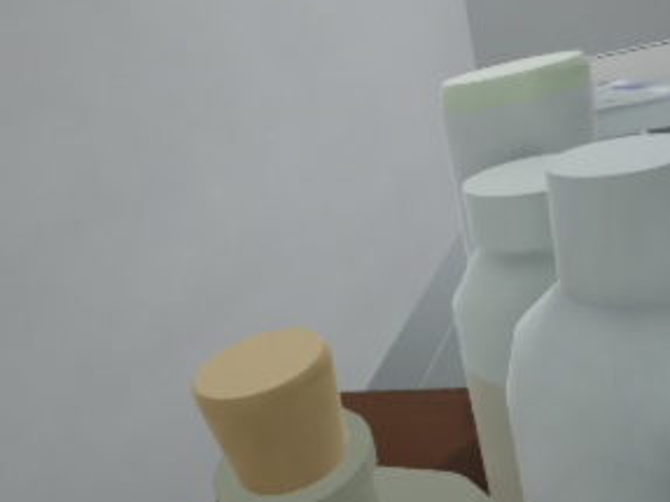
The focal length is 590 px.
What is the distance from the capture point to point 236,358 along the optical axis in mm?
118

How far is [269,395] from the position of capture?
0.336ft

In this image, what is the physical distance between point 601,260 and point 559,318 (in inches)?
0.69

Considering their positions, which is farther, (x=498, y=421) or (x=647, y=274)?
(x=498, y=421)

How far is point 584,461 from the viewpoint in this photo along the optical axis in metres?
0.116

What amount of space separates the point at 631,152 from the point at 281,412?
0.280 feet

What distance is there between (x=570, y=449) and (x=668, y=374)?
25mm

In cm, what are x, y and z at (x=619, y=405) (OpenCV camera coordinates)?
(5.5, 3.0, 11.0)

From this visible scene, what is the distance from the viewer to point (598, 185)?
10.9 centimetres

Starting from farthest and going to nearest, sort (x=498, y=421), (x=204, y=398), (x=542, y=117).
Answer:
(x=542, y=117), (x=498, y=421), (x=204, y=398)

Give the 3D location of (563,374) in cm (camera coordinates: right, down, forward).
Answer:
(4.7, 2.6, 11.8)

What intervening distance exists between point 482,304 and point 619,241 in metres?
0.083

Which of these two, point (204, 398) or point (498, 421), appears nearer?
point (204, 398)

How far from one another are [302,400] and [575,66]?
0.180 m

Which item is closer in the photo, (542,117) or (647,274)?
(647,274)

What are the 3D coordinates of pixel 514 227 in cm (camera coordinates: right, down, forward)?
(5.5, -0.7, 17.8)

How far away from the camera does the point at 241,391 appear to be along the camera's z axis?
105mm

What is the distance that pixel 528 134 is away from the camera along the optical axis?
22.4cm

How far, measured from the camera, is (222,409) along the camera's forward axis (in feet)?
0.340

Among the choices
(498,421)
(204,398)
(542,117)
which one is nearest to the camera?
(204,398)

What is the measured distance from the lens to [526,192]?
17.3 cm

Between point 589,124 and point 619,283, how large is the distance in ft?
0.451

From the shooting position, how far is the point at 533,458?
0.130 metres
